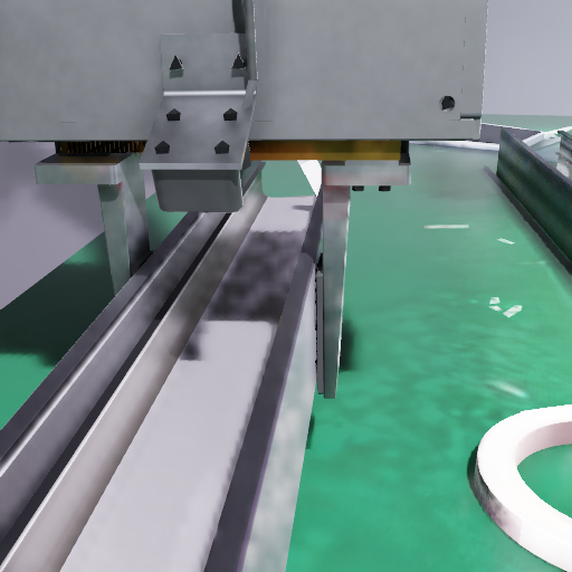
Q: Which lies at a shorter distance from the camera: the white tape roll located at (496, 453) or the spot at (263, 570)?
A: Looks like the spot at (263, 570).
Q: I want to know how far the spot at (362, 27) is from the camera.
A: Around 24 cm.
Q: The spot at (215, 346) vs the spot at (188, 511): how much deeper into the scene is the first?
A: Depth difference is 10 cm.
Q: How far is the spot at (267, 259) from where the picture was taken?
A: 43 cm, roughly.
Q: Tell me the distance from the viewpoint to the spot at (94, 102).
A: Its depth is about 25 cm.
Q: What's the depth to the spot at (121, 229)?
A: Close to 27 cm.
